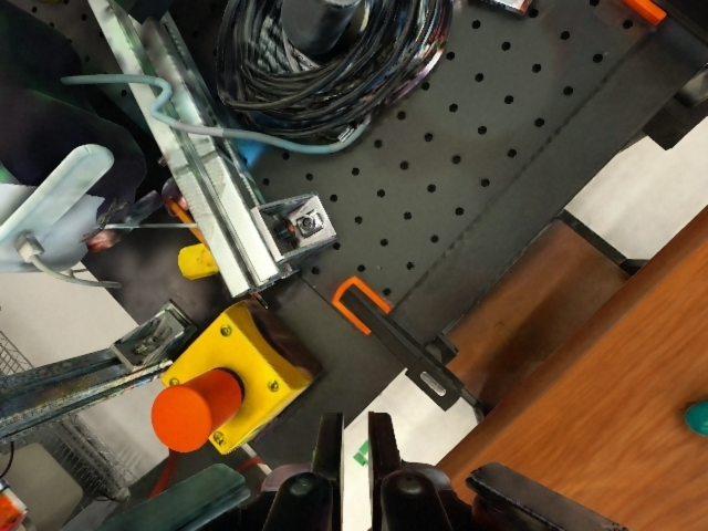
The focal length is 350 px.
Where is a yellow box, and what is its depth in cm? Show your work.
Location: (233, 413)
Edges: (170, 448), (287, 327)
Span in pixels = √((287 − 170)² + (448 − 327)²) = 168 px
Physical span ≈ 10.8 cm
Depth = focal length × physical span ÷ span in pixels = 350 × 10.8 ÷ 168 = 22.5 cm
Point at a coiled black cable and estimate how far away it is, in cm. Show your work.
Location: (262, 17)
Edges: (215, 72), (428, 72)
Span in pixels = 428 − 215 = 213 px
Physical span ≈ 14.1 cm
Depth = focal length × physical span ÷ span in pixels = 350 × 14.1 ÷ 213 = 23.2 cm
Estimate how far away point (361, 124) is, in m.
0.246
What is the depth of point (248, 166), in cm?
27.6
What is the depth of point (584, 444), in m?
0.238
